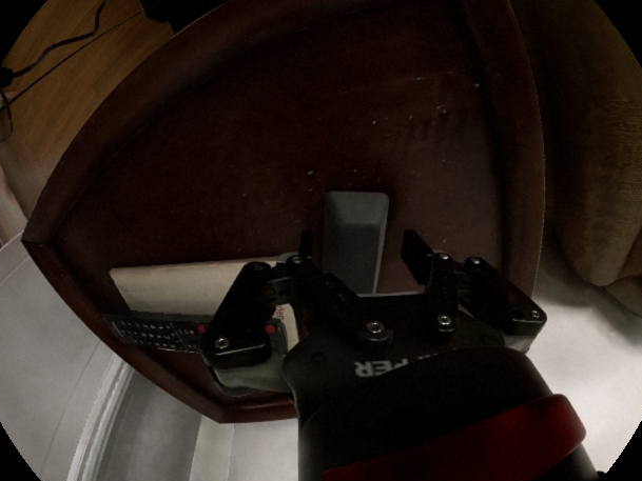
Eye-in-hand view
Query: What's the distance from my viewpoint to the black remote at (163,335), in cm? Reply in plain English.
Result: Roughly 20.1 centimetres.
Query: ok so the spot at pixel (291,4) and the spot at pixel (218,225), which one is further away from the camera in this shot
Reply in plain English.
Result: The farther one is the spot at pixel (218,225).
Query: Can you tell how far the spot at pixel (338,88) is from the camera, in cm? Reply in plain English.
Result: I'd estimate 13.8 centimetres.
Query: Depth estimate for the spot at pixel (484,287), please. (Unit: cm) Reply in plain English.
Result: Roughly 11.5 centimetres from the viewpoint.
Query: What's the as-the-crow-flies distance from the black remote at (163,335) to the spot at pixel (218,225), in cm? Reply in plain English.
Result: 12.9 centimetres
